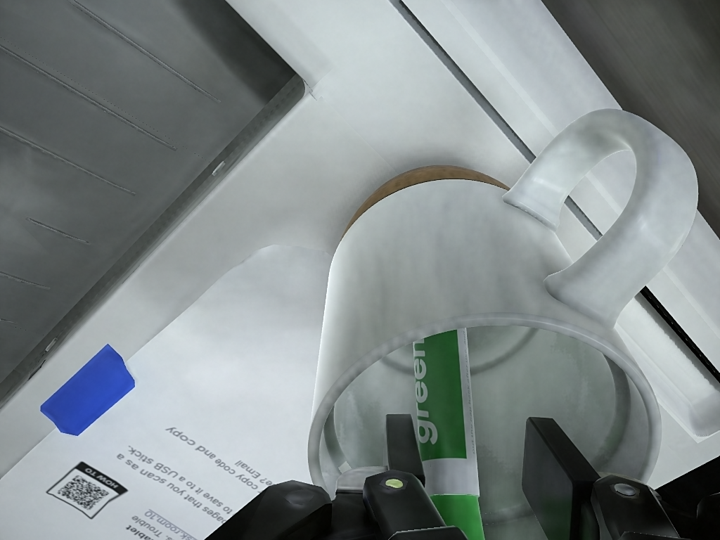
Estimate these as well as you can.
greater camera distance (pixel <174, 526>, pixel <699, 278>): Pixel <174, 526>.
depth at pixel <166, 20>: 27.5cm.
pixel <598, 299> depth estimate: 13.9cm.
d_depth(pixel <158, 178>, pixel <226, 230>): 8.9cm.
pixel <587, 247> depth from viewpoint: 24.9cm.
